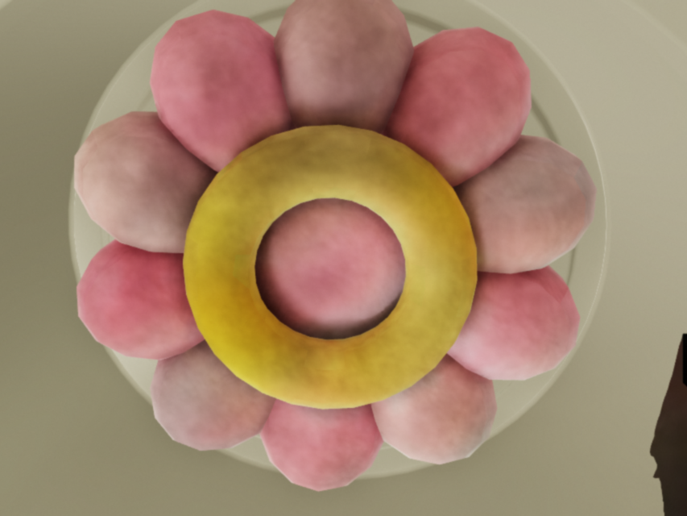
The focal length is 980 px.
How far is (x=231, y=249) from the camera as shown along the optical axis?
0.118 metres

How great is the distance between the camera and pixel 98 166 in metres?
0.122

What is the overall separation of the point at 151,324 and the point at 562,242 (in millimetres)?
53

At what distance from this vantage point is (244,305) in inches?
4.76

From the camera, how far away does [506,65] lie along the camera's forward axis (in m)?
0.118

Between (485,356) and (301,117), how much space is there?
0.039 meters

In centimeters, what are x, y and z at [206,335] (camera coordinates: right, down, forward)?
(-1.7, 1.0, 12.3)

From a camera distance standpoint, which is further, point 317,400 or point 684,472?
point 317,400

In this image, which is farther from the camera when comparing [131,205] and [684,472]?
[131,205]

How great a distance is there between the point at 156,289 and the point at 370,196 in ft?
0.100

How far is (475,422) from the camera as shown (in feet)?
0.430

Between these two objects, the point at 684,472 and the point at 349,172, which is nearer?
the point at 684,472

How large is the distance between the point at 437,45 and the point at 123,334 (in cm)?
5.4

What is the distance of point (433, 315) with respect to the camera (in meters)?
0.120

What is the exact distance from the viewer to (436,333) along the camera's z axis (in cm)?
12.0

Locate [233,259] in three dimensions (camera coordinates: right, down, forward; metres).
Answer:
(-0.013, 0.000, 0.118)

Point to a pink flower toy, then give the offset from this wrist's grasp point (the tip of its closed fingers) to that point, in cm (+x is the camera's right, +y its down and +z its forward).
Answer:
[415, 232], offset (1.1, -1.8, 3.2)

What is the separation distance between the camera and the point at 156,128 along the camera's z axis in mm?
123
